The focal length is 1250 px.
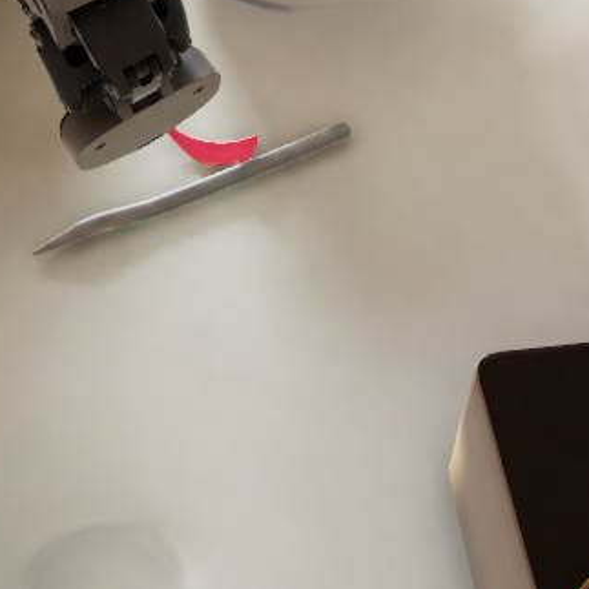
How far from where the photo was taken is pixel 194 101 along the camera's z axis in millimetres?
443

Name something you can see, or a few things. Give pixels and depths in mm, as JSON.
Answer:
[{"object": "grey pen", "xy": [146, 206], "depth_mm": 522}]

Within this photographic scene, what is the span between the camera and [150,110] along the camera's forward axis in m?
0.421

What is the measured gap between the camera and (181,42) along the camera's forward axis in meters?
0.416

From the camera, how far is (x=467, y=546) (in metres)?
0.447
